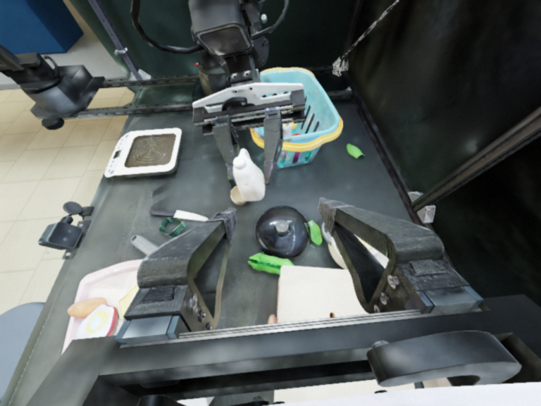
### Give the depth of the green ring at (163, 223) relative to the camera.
40 cm from the camera.

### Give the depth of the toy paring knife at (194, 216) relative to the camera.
41 cm from the camera.

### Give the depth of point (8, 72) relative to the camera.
50 cm from the camera.

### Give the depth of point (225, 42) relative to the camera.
18 cm from the camera.

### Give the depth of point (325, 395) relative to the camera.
20 cm from the camera.

